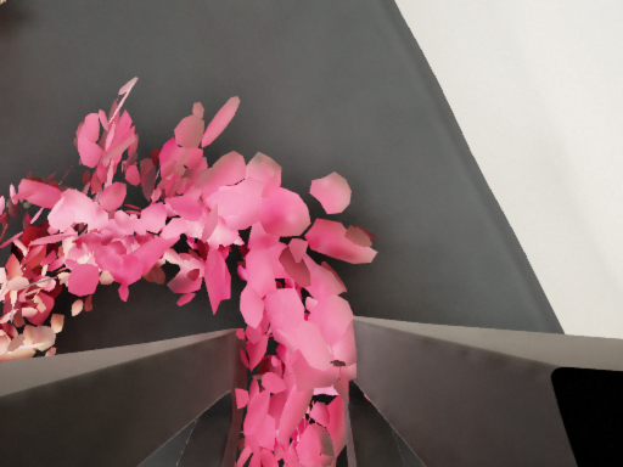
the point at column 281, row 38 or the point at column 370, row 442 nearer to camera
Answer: The point at column 370, row 442
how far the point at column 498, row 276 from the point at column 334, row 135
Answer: 2.3 inches
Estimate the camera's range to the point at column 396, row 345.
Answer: 1.4 inches
